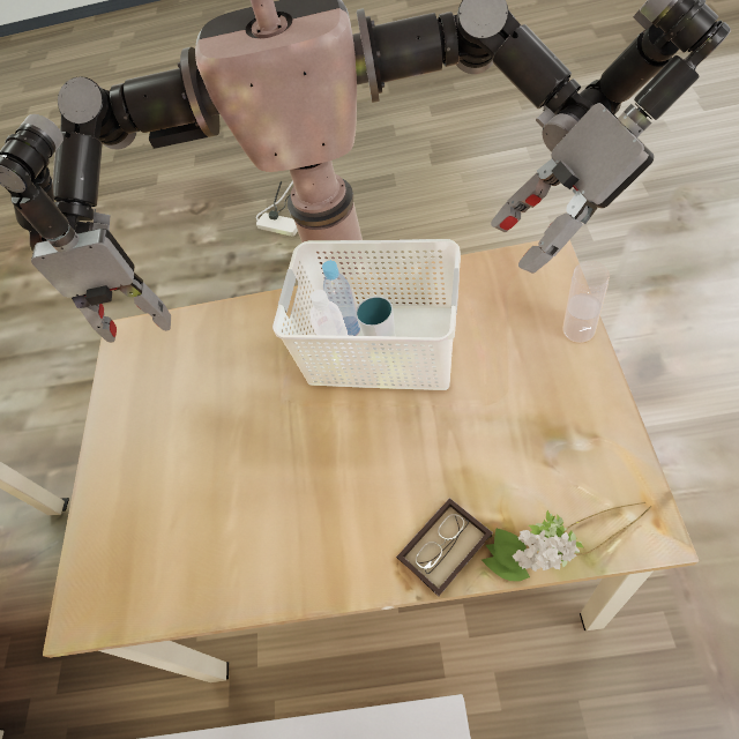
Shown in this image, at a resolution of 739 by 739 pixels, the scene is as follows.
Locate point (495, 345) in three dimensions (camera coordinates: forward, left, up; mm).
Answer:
(1319, -279, 52)

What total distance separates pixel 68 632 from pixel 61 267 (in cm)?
68.3

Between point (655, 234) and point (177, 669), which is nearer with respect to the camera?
point (177, 669)

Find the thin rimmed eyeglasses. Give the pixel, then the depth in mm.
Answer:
[426, 554], 1075 mm

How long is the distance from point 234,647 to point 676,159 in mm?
2554

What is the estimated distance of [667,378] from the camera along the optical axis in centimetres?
202.1

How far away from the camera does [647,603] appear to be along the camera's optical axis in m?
1.66

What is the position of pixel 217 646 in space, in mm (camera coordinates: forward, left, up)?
(1787, 454, -827)

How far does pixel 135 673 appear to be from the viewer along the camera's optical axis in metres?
1.78

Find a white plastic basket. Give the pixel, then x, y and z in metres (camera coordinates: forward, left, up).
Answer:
(419,331), at (1.367, -0.115, 0.086)

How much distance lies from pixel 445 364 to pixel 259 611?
58.1cm

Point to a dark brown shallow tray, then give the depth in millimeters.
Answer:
(476, 530), 1094 millimeters

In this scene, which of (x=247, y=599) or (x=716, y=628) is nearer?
(x=247, y=599)

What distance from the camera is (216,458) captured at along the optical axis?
127.9 centimetres

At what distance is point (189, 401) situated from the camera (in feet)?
4.50

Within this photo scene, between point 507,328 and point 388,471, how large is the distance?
16.75 inches

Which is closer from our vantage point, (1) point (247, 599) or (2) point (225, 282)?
(1) point (247, 599)

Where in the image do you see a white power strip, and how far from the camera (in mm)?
(270, 218), 2721 mm

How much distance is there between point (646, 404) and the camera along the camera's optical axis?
6.503ft

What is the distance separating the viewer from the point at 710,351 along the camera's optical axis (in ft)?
6.72

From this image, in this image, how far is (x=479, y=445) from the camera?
1.20 m

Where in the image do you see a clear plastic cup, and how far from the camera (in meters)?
[589, 306], 1.180 meters
